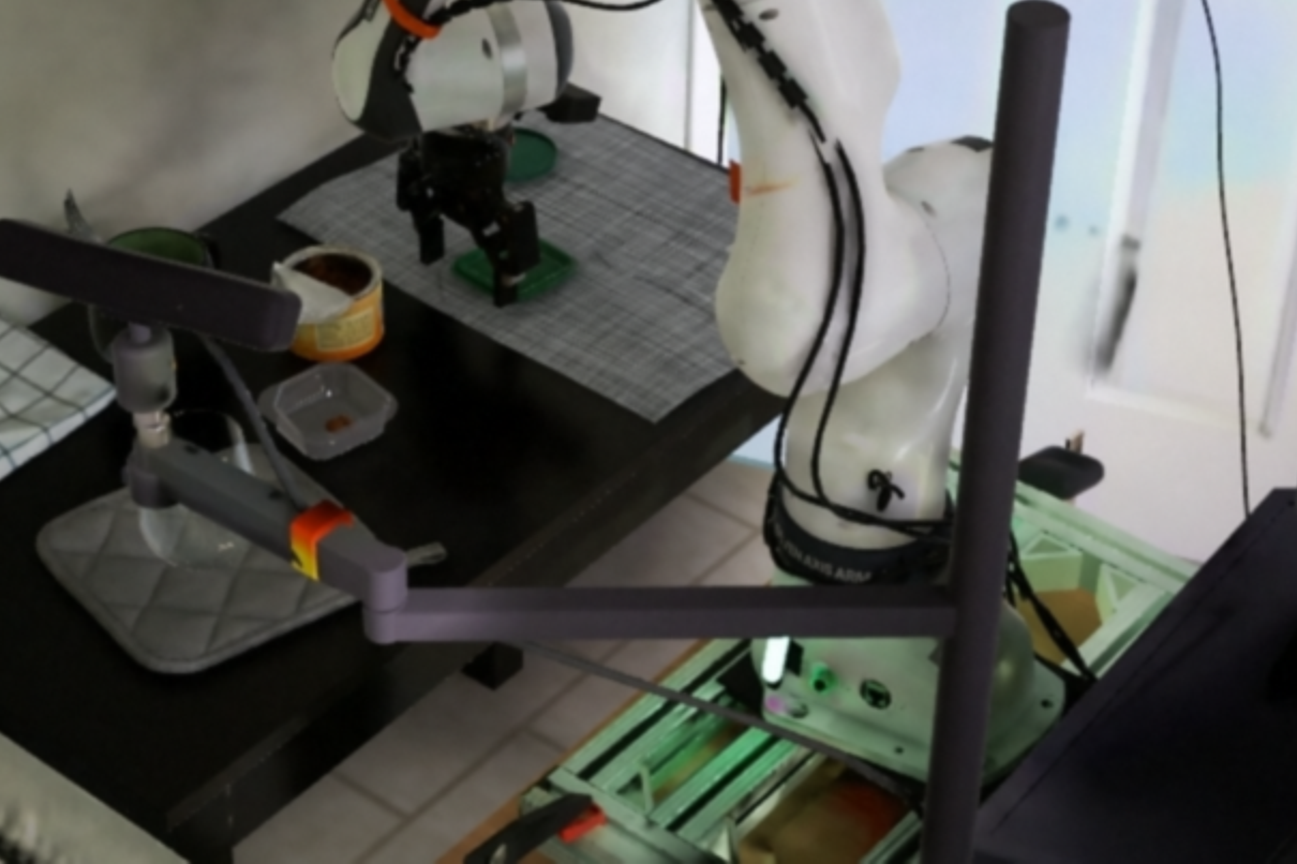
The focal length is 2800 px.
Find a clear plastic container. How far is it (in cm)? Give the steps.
Position in the image: (299, 406)
Edges: (279, 432), (379, 385)
Size in pixels = sqrt((379 - 279)^2 + (432 - 385)^2) = 110 px
Actual size ≈ 8.7 cm
Distance = focal length * actual size / size in pixels = 2800 * 8.7 / 110 = 221.5 cm
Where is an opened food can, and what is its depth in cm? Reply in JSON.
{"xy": [322, 331], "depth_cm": 228.2}
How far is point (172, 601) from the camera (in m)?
2.033
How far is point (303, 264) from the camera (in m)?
2.336
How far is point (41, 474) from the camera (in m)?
2.168
